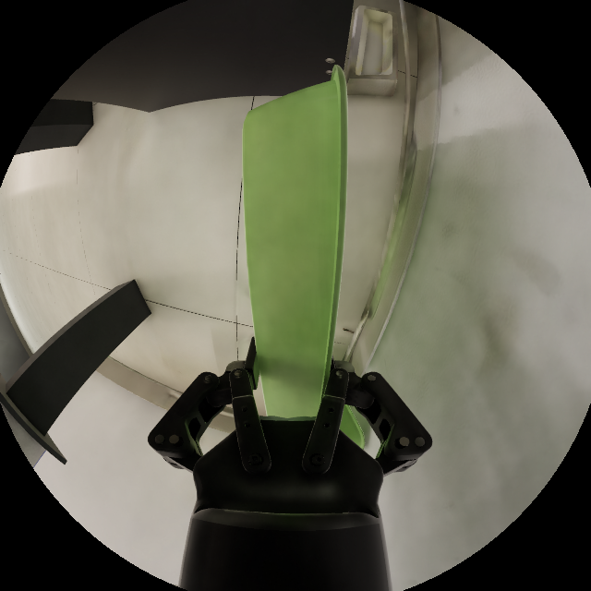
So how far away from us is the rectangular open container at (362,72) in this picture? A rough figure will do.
9 inches.
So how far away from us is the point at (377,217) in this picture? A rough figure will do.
14 inches.
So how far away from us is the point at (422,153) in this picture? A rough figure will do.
9 inches.
